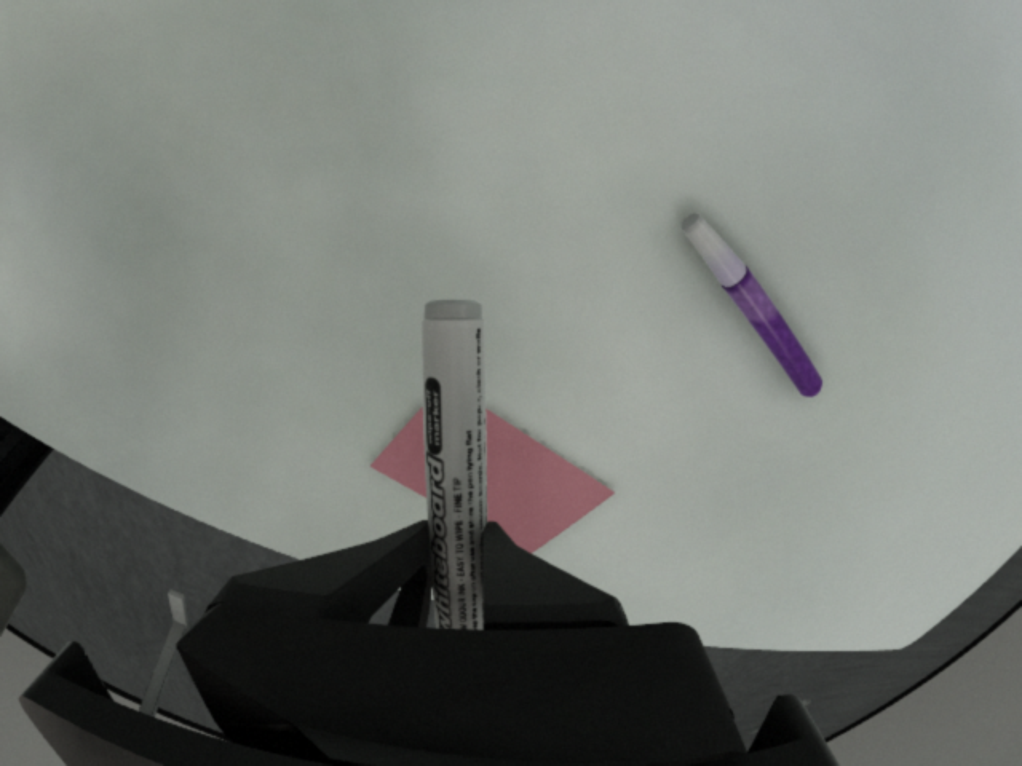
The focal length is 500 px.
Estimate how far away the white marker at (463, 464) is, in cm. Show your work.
Physical size ~ 1.6 cm
Opposite edges: (425, 465), (486, 464)
Size in pixels = sqrt((486 - 425)**2 + (465 - 464)**2) = 61 px
Depth = focal length * physical size / size in pixels = 500 * 1.6 / 61 = 13.1 cm
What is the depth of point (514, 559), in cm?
8.9
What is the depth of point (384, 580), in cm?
8.7
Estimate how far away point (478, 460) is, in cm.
12.4
